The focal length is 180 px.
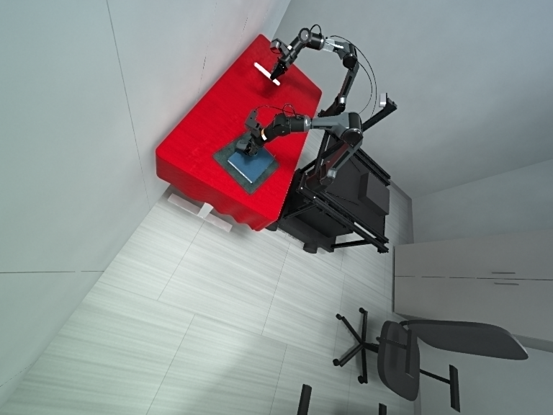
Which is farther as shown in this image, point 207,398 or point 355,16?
point 355,16

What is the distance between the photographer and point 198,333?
4.012ft

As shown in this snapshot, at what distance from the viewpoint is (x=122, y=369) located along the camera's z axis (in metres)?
1.005

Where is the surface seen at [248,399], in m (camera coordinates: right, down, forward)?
(-0.192, 1.327, 1.264)

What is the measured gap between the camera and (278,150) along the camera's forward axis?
3.394 feet

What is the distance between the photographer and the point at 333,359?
168.9 centimetres

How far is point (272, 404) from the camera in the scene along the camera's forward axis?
1330 millimetres

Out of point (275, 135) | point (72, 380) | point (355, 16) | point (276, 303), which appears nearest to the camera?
point (275, 135)

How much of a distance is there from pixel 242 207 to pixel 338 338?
1.740 metres

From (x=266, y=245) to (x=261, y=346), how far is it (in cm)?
77.0

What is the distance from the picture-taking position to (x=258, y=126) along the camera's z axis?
0.754 m

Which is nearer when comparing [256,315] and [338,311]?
[256,315]

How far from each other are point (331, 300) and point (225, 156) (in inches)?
69.02

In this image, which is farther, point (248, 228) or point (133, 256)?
point (248, 228)

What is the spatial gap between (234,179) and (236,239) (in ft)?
2.681

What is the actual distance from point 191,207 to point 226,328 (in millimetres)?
927

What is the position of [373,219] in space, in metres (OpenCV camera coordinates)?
(0.702, 0.086, 1.324)

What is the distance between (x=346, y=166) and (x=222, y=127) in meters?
0.904

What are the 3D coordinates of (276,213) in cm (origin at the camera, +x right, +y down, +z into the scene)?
(-0.2, 3.0, 90.7)

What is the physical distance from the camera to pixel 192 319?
4.032 feet

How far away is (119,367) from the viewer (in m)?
1.002

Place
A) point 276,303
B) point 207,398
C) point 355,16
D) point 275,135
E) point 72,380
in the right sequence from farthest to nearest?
point 355,16, point 276,303, point 207,398, point 72,380, point 275,135

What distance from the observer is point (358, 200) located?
4.256ft
